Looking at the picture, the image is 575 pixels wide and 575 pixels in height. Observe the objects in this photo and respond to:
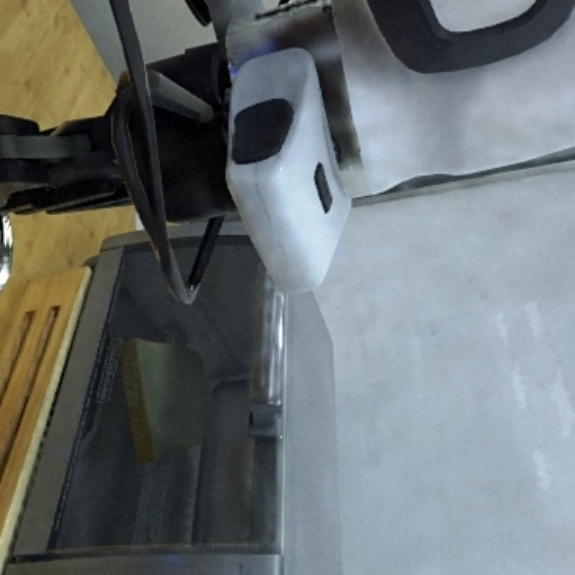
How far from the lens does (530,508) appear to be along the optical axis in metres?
0.589

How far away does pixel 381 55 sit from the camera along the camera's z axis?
22.6cm

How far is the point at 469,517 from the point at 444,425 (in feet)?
0.385

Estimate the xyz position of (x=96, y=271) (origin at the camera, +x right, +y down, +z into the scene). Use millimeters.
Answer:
(-174, -11, 537)

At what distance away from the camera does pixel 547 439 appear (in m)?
0.635

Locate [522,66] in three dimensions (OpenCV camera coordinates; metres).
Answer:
(0.087, -0.080, 0.219)

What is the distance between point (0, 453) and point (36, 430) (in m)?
0.030

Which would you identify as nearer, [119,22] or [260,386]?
[119,22]

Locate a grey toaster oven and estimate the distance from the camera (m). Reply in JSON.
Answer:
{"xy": [199, 561], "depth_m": 0.340}

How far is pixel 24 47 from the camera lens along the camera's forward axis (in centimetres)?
64.4

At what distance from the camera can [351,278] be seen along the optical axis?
2.878ft

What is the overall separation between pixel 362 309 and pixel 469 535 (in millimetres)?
351

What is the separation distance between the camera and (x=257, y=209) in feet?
0.689

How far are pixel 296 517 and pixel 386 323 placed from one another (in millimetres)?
448

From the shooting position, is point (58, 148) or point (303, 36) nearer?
point (303, 36)

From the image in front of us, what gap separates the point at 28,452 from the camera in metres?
0.411

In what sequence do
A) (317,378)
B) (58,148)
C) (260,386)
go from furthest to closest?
(317,378), (260,386), (58,148)

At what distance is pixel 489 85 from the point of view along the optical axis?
0.223 meters
